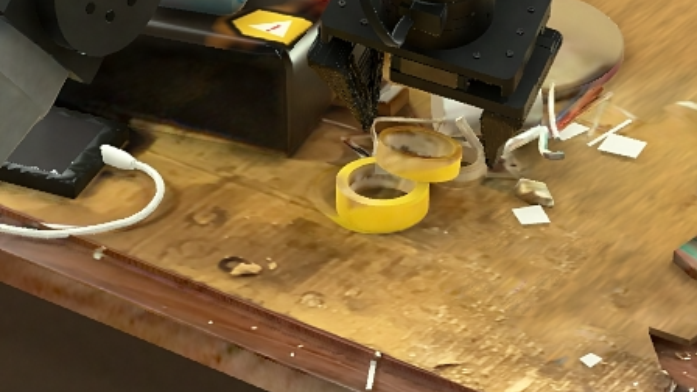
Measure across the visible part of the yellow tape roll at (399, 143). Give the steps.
Real size ≈ 4.5 cm
Opposite edges: (376, 147), (460, 160)
Size in pixels = √((460 - 376)² + (160 - 147)²) = 85 px
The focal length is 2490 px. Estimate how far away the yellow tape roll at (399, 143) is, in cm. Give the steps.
Distance = focal length · real size / size in pixels = 2490 · 4.5 / 85 = 131.8 cm
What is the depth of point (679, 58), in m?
1.477
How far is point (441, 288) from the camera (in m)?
1.256
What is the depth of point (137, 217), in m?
1.294
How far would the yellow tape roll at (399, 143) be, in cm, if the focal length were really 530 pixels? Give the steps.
Distance = focal length · real size / size in pixels = 530 · 4.5 / 85 = 28.1 cm
